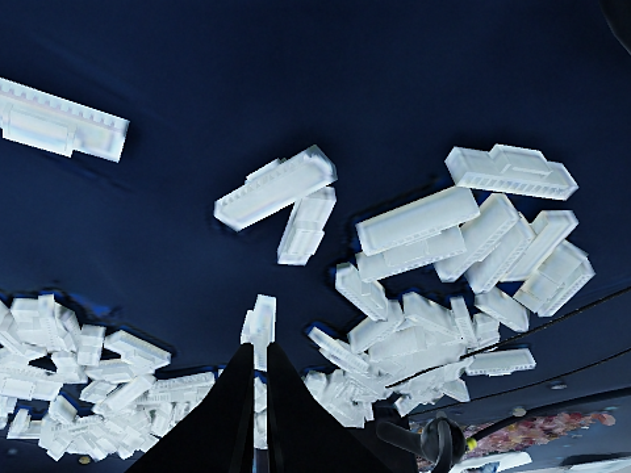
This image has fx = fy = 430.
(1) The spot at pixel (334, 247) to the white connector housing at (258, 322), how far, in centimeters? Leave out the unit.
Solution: 4.0
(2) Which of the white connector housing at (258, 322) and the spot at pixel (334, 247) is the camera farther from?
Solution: spot at pixel (334, 247)
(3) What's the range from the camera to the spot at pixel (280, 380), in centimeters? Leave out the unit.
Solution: 8.5
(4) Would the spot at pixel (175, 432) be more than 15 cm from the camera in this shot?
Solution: Nope
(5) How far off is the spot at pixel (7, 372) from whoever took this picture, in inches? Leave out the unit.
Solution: 6.3
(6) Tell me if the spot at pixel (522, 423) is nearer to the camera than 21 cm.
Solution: Nope
